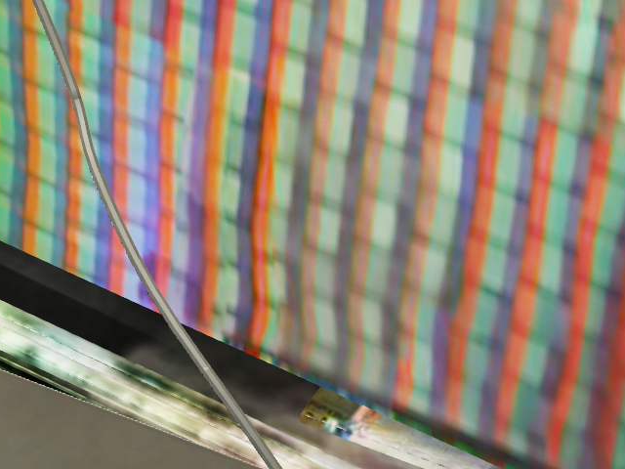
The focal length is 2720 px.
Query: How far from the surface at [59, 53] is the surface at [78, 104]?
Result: Around 20 mm
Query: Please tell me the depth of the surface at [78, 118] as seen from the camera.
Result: Around 982 mm
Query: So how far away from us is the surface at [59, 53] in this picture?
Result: Around 986 mm
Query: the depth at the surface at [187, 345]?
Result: Around 960 mm
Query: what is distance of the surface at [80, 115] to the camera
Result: Around 983 mm
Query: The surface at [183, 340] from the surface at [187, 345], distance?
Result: Around 2 mm
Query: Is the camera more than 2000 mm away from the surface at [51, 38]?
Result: No
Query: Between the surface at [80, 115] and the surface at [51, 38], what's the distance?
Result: Around 31 mm
